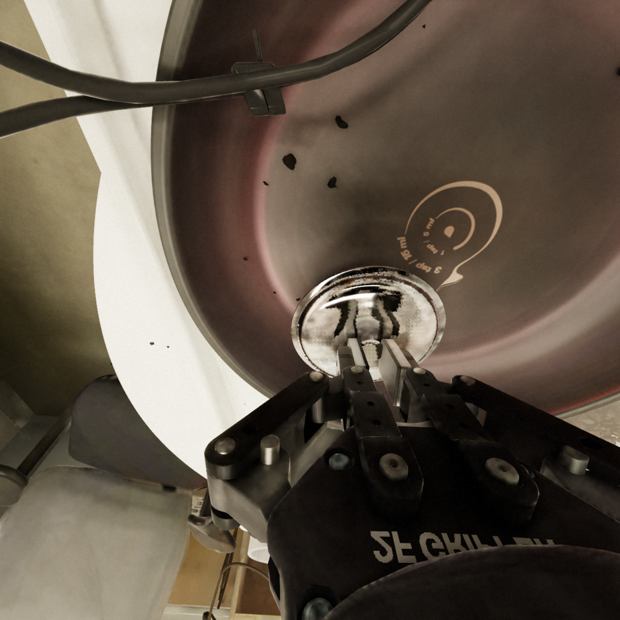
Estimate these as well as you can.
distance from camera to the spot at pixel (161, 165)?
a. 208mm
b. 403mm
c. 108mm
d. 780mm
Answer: c
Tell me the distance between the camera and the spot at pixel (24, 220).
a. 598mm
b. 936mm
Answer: b
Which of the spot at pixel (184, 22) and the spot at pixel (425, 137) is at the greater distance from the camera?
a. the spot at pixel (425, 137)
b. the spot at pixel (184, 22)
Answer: a
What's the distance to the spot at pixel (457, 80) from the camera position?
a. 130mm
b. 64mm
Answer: a
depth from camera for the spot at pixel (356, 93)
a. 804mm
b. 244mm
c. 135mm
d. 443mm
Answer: c
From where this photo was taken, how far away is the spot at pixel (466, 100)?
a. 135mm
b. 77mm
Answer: a
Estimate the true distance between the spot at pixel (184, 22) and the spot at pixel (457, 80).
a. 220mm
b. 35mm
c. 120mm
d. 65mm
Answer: c
